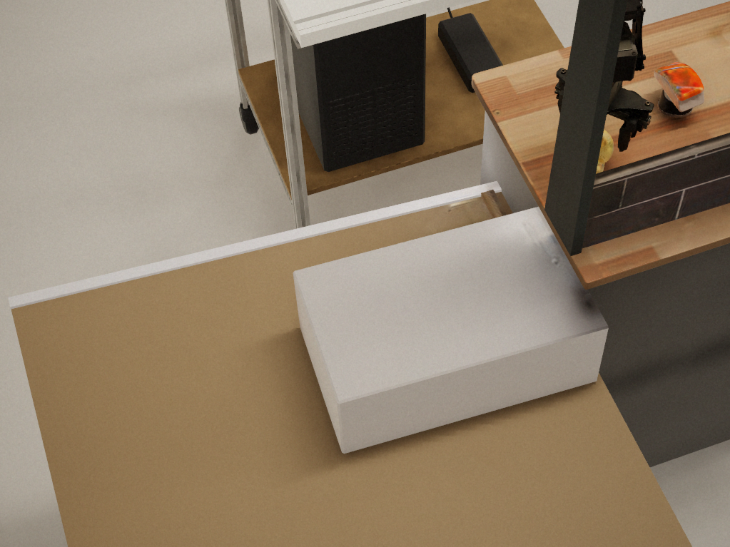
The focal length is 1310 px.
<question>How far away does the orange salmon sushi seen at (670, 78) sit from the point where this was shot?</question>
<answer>1.35 m</answer>
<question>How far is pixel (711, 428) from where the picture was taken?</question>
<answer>1.77 m</answer>
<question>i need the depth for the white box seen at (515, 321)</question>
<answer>1.27 m</answer>
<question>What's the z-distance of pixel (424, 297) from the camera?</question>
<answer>1.29 m</answer>
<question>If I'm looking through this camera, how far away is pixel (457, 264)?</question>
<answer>1.31 m</answer>
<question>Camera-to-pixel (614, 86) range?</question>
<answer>1.25 m</answer>
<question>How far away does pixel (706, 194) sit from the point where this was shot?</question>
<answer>1.29 m</answer>
